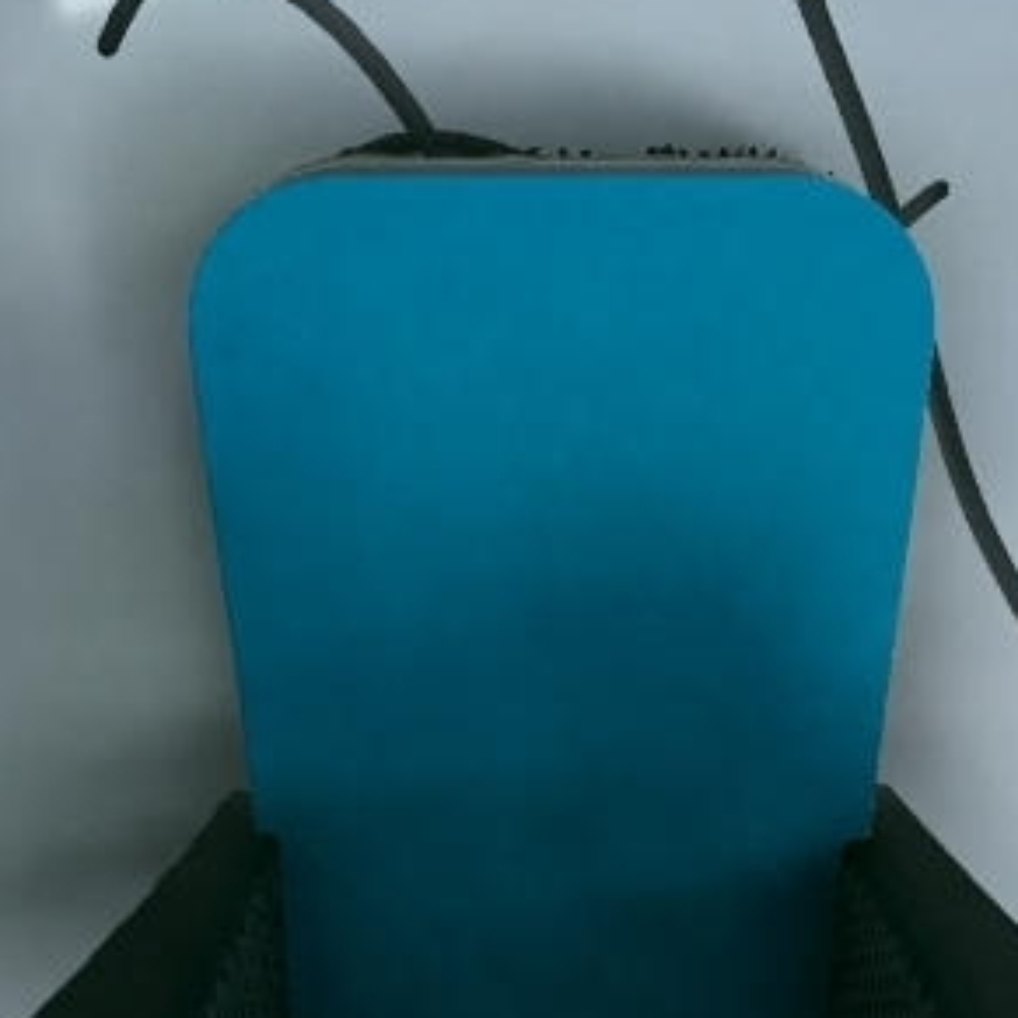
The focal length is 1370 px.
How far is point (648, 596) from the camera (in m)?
0.10
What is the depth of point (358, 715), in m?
0.10
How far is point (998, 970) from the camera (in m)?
0.09
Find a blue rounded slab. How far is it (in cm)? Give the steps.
Position in the image: (484, 732)
Edge pixels: (244, 731), (880, 731)
Size in pixels = 880 - 244 = 636 px
Actual size ≈ 4.7 cm
Distance = focal length · actual size / size in pixels = 1370 · 4.7 / 636 = 10.1 cm
